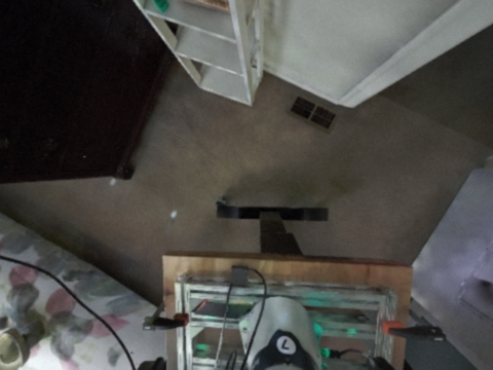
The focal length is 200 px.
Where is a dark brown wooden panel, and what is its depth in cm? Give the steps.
Pixel: (98, 103)
Endpoints: (89, 82), (121, 93)
Apparent span = √((121 − 89)² + (93 − 82)²) = 34 px
Actual span ≈ 14.9 cm
Depth = focal length × actual span / apparent span = 200 × 14.9 / 34 = 87.6 cm
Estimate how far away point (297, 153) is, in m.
1.180
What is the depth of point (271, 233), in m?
0.739
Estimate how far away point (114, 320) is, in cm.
110.7
